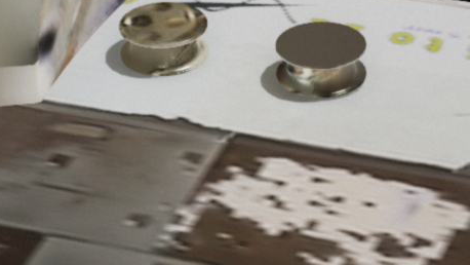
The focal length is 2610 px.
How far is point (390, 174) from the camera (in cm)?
65.9
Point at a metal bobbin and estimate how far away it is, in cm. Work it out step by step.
Pixel: (334, 65)
Edges: (283, 59), (358, 59)
Apparent span = 358 - 283 = 75 px
Real span ≈ 2.0 cm
Distance from the camera = focal length * real span / apparent span = 2610 * 2.0 / 75 = 69.6 cm
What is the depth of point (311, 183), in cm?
65.7
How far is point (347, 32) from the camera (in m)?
0.702
